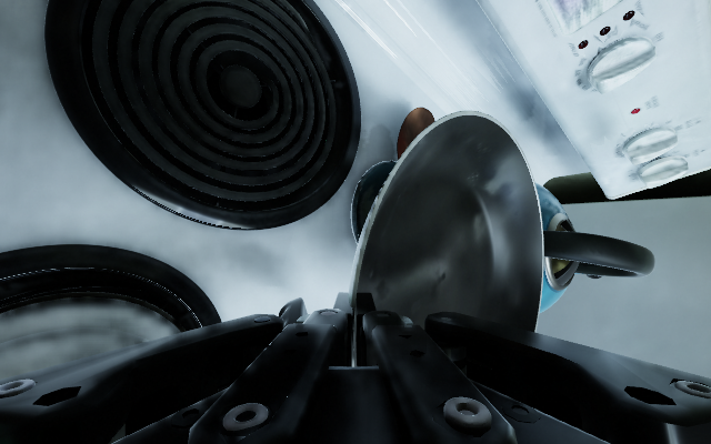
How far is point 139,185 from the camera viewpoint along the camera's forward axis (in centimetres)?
20.6

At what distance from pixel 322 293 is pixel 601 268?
1.161 ft

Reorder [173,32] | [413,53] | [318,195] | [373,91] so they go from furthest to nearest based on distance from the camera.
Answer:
[413,53]
[373,91]
[318,195]
[173,32]

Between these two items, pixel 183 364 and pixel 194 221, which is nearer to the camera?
pixel 183 364

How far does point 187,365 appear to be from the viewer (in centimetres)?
6.6

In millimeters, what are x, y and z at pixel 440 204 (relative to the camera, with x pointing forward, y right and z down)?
(197, 57, -11)

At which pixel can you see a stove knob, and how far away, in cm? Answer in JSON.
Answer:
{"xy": [610, 62], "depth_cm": 29.8}

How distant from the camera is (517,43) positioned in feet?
0.969

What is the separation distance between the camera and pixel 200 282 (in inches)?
9.15

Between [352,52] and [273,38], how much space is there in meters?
0.100

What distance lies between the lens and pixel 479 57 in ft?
1.263

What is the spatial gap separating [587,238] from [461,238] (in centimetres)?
15.8

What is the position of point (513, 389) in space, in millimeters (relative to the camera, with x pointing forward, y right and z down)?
(67, 36, 38)

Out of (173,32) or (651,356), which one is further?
(651,356)

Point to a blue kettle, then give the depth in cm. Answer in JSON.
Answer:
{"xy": [612, 255], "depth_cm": 27.6}

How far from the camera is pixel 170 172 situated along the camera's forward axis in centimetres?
21.2

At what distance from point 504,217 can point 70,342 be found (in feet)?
0.903

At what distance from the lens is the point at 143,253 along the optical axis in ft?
0.692

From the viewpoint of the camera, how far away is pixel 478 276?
0.235 m
